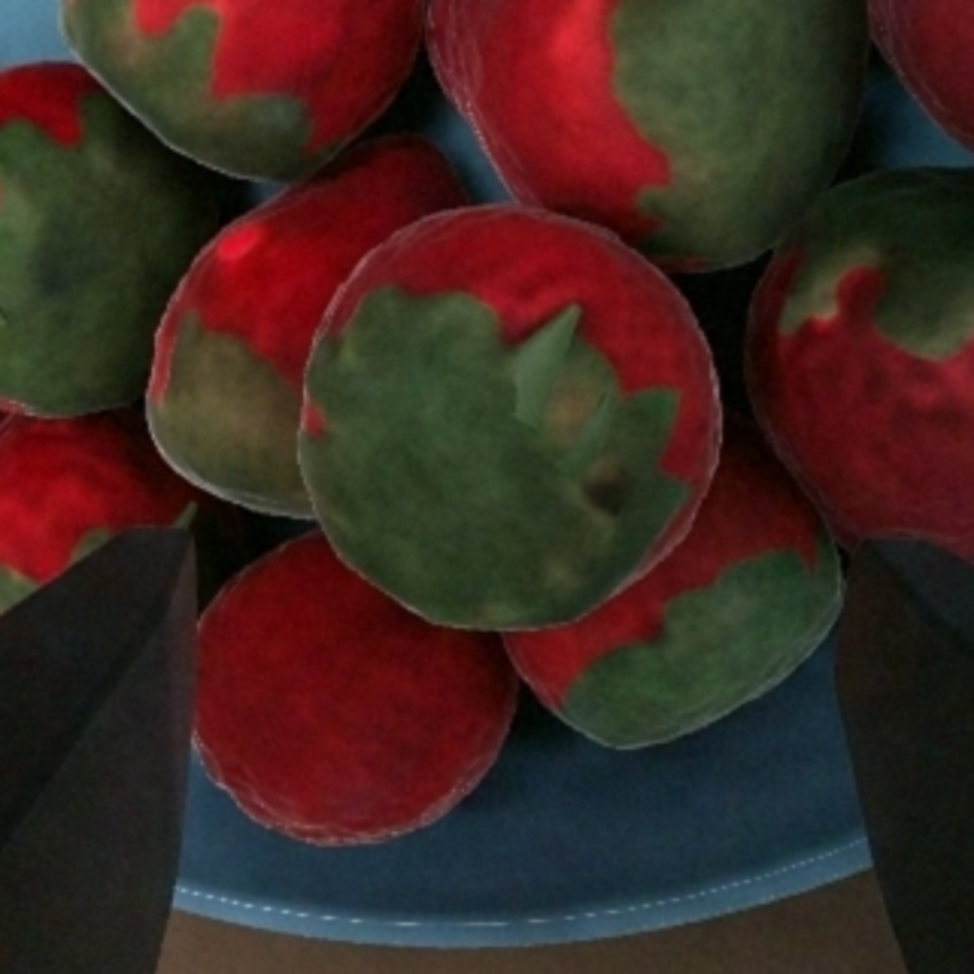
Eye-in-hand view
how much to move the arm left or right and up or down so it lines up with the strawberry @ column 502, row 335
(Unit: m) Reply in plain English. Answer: Go 0.000 m to the left and 0.011 m up.
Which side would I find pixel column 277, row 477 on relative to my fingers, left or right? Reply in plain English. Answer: For pixel column 277, row 477, it's left.
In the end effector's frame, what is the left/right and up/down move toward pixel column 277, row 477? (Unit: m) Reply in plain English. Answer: Aligning the claw with pixel column 277, row 477 in the gripper frame takes 0.017 m to the left and 0.010 m down.
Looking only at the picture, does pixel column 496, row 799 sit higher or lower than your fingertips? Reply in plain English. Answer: In the picture, pixel column 496, row 799 appears lower than the fingertips.
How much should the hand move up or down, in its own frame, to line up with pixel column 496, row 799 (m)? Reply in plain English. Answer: Move 0.049 m down.
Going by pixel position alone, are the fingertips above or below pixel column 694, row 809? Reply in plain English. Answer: The fingertips appear above pixel column 694, row 809 in the camera image.
